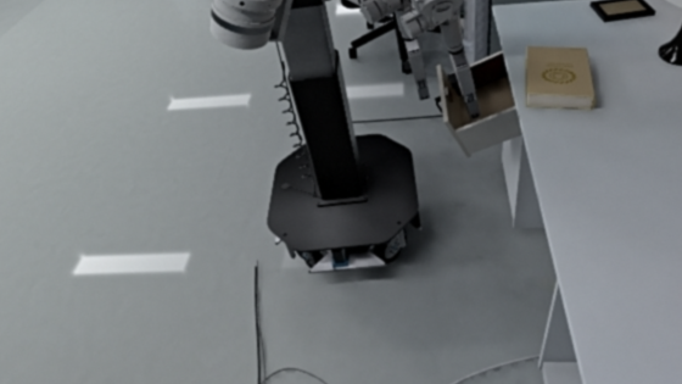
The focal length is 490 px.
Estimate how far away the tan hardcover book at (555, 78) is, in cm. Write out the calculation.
Actual size ≈ 15.8 cm
Edges: (526, 78), (591, 78)
Size in pixels = 591 − 526 = 65 px
Distance from the camera = focal length × actual size / size in pixels = 490 × 15.8 / 65 = 119.1 cm
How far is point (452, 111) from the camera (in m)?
1.637
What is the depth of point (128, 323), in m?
1.730
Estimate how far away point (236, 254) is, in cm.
190.1
